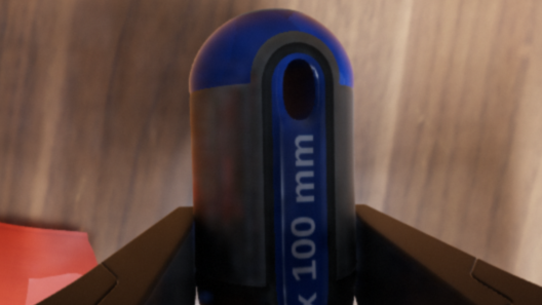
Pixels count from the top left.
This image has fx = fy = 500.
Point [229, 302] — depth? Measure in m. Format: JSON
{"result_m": 0.091}
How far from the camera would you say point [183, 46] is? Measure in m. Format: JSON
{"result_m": 0.158}
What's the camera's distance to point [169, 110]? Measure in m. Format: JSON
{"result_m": 0.157}
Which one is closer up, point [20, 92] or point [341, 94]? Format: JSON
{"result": "point [341, 94]"}
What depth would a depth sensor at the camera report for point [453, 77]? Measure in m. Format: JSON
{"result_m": 0.167}
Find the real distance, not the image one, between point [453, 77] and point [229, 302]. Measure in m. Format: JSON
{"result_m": 0.114}
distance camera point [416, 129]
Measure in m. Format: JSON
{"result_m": 0.165}
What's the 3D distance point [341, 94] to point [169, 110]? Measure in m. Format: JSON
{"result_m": 0.077}
